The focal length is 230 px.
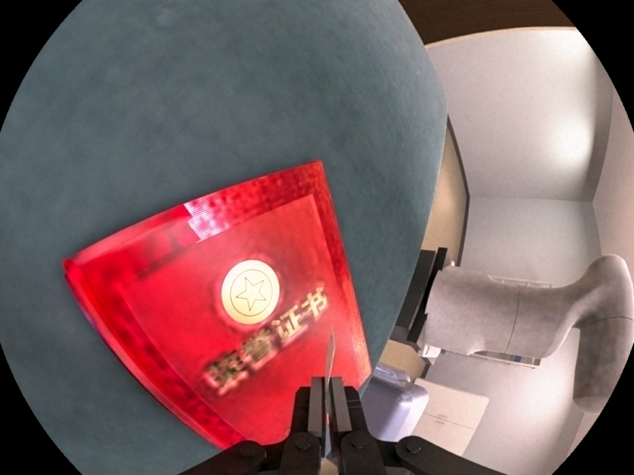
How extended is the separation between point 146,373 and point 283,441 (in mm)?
69

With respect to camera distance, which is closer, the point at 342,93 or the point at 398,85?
the point at 342,93

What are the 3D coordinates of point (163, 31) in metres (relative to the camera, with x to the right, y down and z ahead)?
(-0.081, -0.109, 0.066)

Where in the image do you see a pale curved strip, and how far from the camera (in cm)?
[332, 343], 9.1 cm

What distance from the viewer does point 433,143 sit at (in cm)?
32.5

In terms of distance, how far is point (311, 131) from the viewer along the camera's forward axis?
0.144m

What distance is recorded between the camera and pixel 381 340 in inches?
9.23

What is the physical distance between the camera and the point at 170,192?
88mm

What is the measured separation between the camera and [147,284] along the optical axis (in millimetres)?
76

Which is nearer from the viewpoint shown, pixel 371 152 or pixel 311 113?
pixel 311 113

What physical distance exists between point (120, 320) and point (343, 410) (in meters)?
0.099

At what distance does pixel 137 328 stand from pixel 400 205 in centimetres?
24.8

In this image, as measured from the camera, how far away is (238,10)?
91mm

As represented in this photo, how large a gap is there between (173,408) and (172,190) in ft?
0.364

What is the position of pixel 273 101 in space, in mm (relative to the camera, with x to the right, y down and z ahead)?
(-26, -83, 122)

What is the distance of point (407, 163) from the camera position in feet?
0.822

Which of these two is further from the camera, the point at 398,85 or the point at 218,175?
the point at 398,85

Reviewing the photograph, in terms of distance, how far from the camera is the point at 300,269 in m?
0.134
